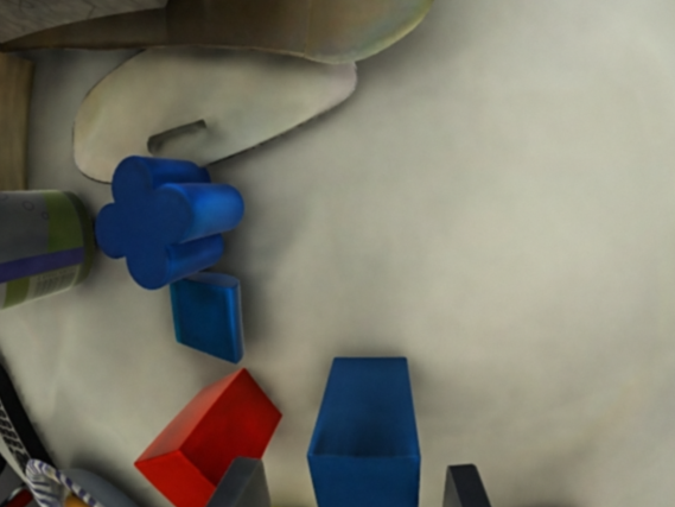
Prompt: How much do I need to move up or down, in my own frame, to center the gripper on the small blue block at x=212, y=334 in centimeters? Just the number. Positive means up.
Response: +3.4

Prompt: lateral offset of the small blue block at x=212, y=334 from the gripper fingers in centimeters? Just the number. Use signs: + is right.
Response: -5.5

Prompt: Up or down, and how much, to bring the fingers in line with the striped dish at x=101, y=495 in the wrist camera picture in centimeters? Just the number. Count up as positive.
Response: -10.0

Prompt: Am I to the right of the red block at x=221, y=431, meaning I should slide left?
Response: yes

